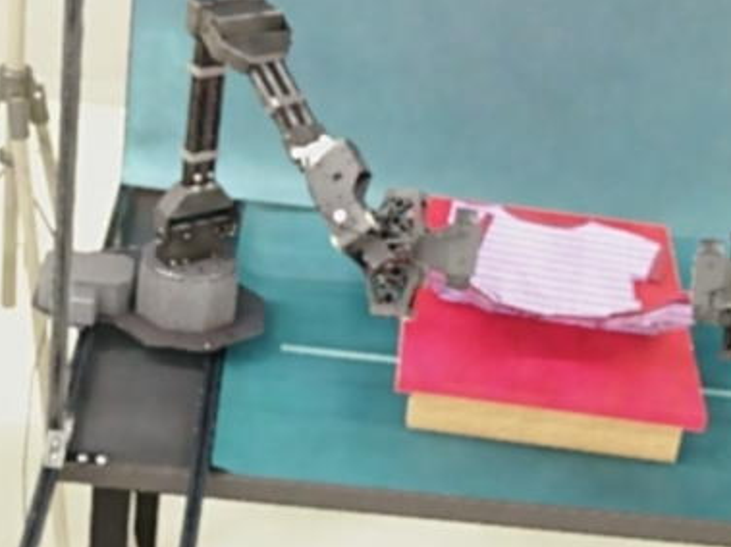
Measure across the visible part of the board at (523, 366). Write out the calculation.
Physical size ≈ 37.0 cm
Edges: (399, 350), (699, 390)
Apparent size = √((699 - 399)² + (390 - 350)²) = 303 px
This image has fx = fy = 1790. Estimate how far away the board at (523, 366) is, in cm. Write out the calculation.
Depth = focal length · physical size / apparent size = 1790 · 37.0 / 303 = 218.6 cm
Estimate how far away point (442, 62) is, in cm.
260.6
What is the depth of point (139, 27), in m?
2.579
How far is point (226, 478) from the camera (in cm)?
205.8
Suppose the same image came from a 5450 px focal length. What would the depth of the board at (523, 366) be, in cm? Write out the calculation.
Depth = focal length · physical size / apparent size = 5450 · 37.0 / 303 = 665.5 cm
